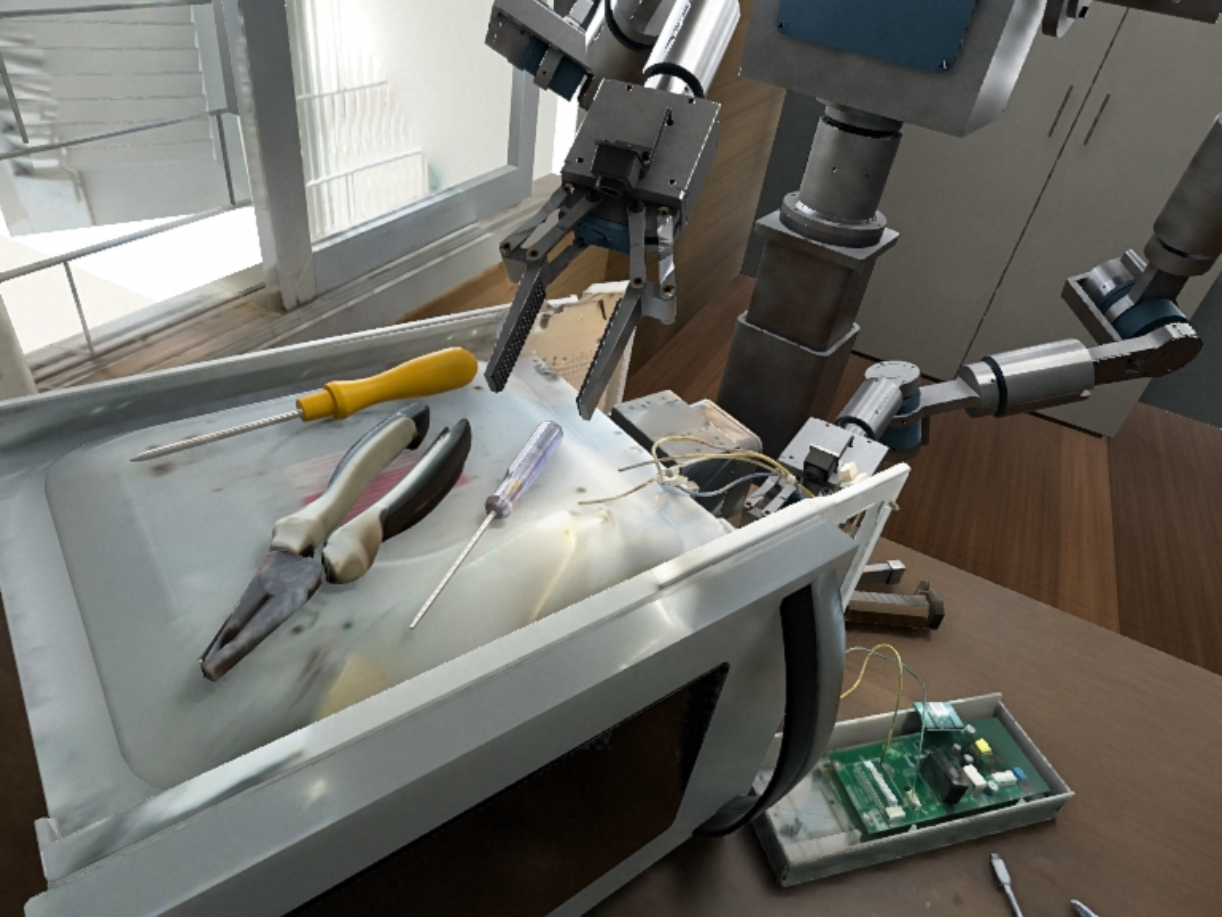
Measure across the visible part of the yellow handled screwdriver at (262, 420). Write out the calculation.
Physical size ≈ 20.7 cm
Edges: (138, 454), (477, 362)
Size in pixels = sqrt((477 - 138)^2 + (454 - 362)^2) = 351 px
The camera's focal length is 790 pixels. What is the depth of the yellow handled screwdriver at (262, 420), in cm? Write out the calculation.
Depth = focal length * physical size / size in pixels = 790 * 20.7 / 351 = 46.6 cm
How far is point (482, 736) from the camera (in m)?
0.326
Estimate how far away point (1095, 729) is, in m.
0.752
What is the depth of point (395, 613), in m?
0.384
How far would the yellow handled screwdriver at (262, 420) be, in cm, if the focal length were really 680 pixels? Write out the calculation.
Depth = focal length * physical size / size in pixels = 680 * 20.7 / 351 = 40.1 cm
